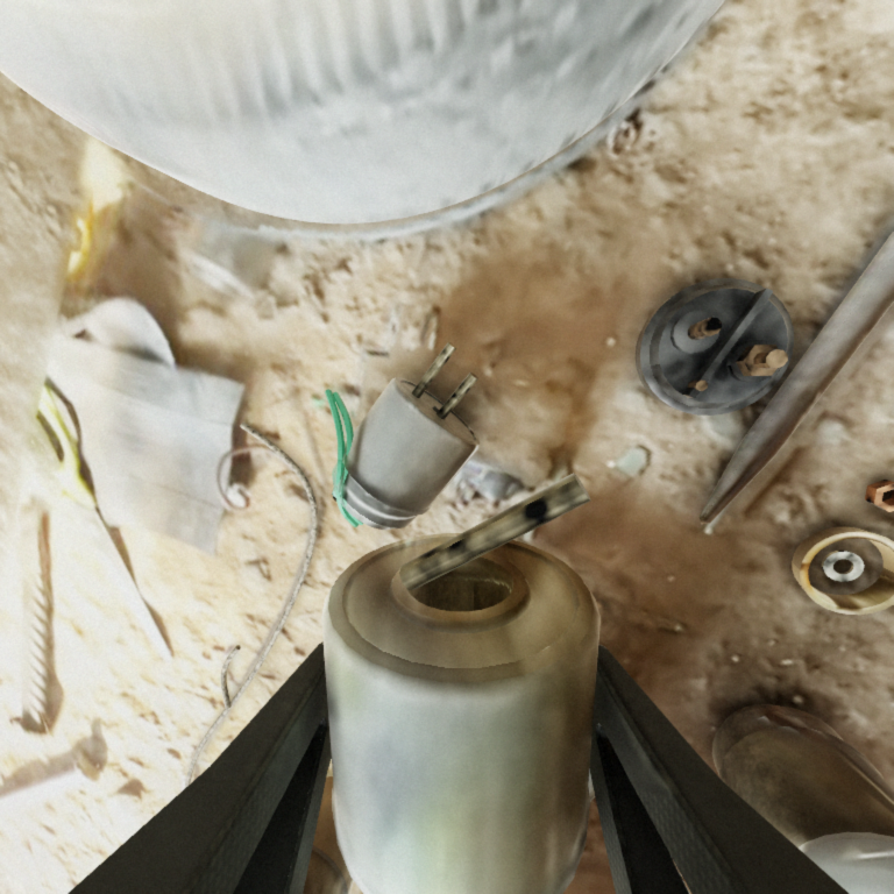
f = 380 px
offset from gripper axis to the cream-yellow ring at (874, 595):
right: 0.21 metres / down: 0.06 metres
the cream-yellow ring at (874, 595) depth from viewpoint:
0.19 metres
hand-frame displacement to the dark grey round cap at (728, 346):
right: 0.12 metres / up: 0.06 metres / forward: 0.11 metres
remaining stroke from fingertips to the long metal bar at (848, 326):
0.12 metres
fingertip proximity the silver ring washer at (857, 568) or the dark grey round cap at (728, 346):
the dark grey round cap
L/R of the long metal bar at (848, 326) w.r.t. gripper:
right
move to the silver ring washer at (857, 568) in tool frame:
right: 0.21 metres / down: 0.05 metres / forward: 0.09 metres
